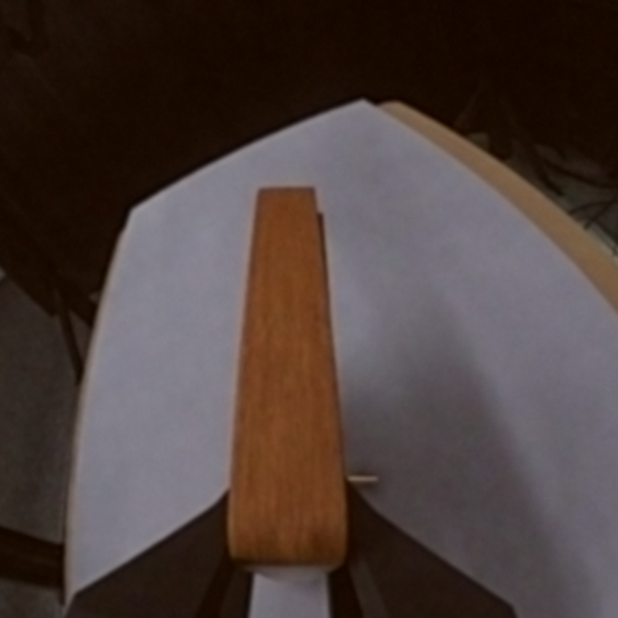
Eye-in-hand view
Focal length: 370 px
Q: Do you think the point at x=617, y=321 or the point at x=419, y=197 is closer to the camera?
A: The point at x=617, y=321.
Q: Tell me how far into the scene the point at x=235, y=446 sits, measured from the camera. No need to be exact. Don't use digits.
A: Six centimetres.
Q: farther from camera: the point at x=111, y=404 or the point at x=132, y=473?
A: The point at x=111, y=404.
